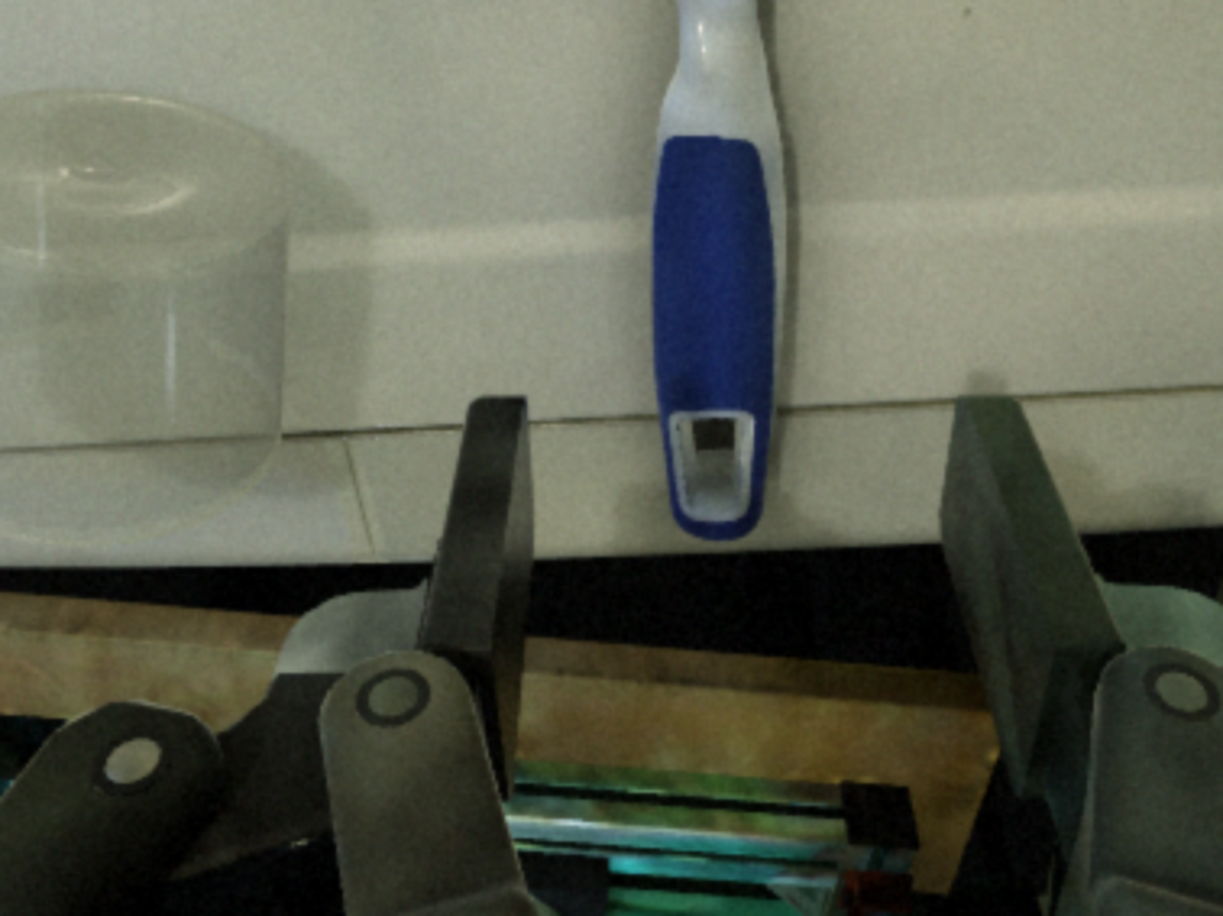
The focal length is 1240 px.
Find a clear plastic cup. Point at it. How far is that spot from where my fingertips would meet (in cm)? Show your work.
Where the fingertips would meet: at (742, 450), depth ≈ 14.5 cm
Clear plastic cup: at (53, 347), depth ≈ 19.0 cm
Forward = object depth - fingertip depth = 19.0 - 14.5 = 4.5 cm
Right of the fingertips ≈ -10.2 cm
Down from the fingertips ≈ -1.0 cm
Distance = √(forward² + right² + down²) = √(4.5² + (-10.2)² + (-1.0)²) = 11.2 cm
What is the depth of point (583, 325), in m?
0.26
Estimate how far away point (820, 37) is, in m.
0.23
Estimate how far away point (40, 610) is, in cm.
66.4
